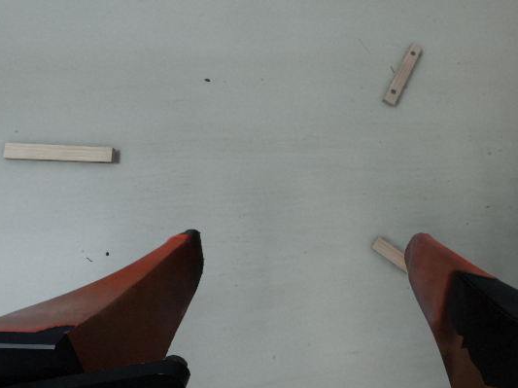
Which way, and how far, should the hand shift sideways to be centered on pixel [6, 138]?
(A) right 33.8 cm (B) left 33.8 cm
B
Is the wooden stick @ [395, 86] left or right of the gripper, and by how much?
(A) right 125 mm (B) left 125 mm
A
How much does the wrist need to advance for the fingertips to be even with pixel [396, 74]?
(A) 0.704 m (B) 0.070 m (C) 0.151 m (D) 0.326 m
D
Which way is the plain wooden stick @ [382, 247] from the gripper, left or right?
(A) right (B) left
A
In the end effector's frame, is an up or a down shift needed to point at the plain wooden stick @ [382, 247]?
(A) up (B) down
B
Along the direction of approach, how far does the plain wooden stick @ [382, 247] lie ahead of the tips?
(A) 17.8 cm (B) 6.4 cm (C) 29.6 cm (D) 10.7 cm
A
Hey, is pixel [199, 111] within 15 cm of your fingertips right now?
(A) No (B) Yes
A
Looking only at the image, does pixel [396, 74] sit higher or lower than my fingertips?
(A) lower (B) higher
B
